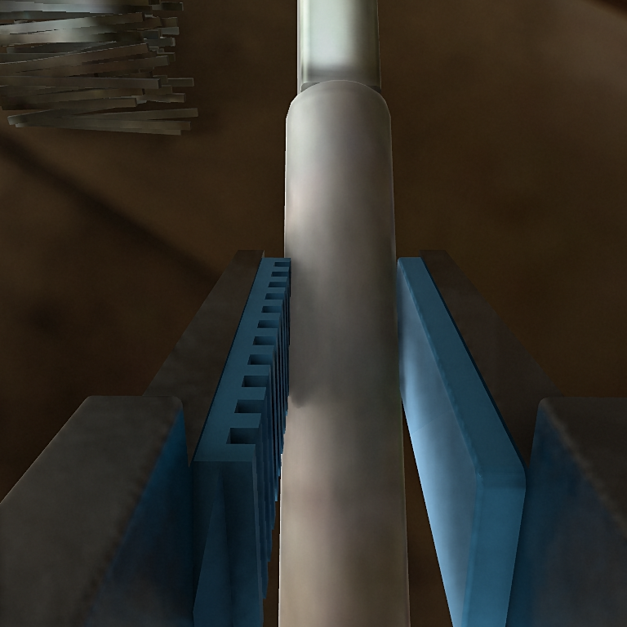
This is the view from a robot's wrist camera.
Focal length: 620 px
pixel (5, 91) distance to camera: 12.2 cm
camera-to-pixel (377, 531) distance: 7.2 cm
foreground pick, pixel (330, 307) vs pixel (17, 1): pixel (330, 307)
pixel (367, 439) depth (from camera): 7.4 cm
